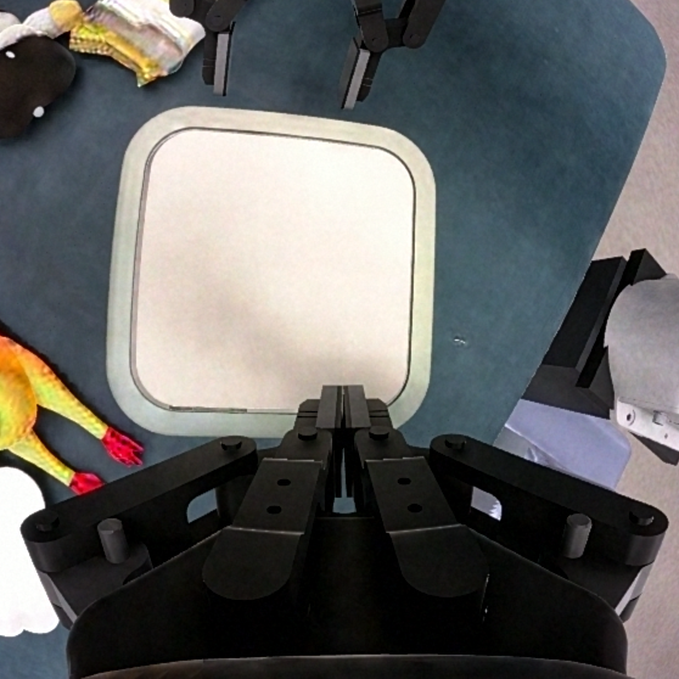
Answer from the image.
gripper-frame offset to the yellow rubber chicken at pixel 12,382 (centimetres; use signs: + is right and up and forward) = [-21.8, -2.6, 9.9]
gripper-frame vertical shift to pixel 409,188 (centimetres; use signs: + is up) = 8.0
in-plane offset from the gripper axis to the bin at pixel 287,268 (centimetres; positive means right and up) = [-2.2, 4.6]
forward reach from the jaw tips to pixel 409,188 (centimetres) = 6.7
